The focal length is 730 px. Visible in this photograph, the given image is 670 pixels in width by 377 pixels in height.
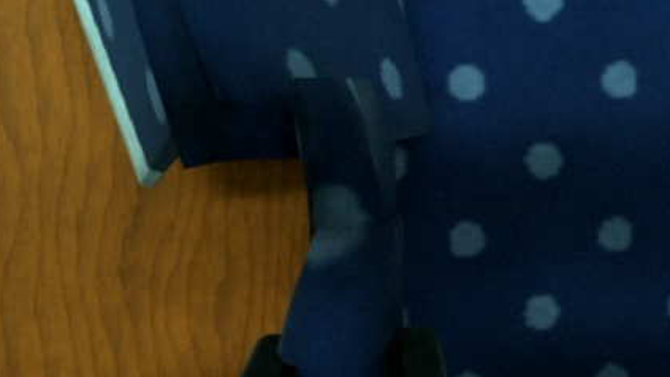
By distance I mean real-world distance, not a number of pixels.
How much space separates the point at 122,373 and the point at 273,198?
55 millimetres

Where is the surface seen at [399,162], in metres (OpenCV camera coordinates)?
(0.015, -0.006, 0.163)

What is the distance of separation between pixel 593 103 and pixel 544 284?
0.044m

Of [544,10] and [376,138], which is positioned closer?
[376,138]

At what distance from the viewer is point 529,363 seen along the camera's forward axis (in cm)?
17.1

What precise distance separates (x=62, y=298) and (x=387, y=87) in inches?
3.64

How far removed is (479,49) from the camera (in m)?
0.162

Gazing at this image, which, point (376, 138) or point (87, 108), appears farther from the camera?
point (87, 108)

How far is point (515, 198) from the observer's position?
16.6 centimetres

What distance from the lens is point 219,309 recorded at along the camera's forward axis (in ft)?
0.578

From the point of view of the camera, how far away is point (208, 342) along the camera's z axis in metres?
0.177

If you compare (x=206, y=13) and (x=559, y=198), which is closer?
(x=206, y=13)

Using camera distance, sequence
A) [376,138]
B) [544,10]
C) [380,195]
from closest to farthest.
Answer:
[380,195] → [376,138] → [544,10]

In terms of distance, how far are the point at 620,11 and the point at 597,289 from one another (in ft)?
0.212

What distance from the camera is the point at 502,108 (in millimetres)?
163

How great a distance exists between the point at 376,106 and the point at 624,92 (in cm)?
6.7

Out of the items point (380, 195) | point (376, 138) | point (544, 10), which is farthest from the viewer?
point (544, 10)

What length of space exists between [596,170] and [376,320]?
10.7 centimetres

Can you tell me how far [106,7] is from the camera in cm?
12.2

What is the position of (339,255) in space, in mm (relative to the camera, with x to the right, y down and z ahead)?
(1, 8, 82)

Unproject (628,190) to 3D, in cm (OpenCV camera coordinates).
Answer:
(6.9, 0.1, 16.8)

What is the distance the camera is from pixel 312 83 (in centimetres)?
9.1

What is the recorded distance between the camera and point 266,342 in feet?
0.273
